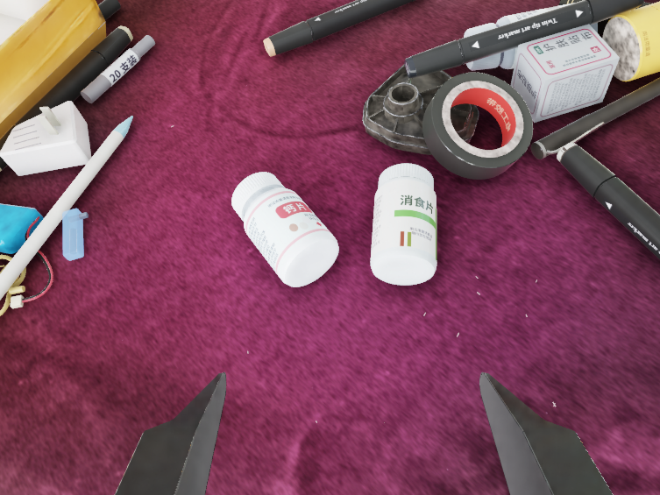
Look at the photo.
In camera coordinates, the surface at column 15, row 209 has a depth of 34.1 cm.
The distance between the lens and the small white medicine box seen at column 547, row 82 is 32.0 cm.
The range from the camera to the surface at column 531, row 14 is 35.1 cm.
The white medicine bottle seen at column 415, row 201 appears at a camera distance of 28.5 cm.
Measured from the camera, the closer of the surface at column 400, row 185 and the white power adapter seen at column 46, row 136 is the surface at column 400, row 185.
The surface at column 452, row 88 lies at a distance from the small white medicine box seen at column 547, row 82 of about 5.4 cm.
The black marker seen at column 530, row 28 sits 33.4 cm from the camera.
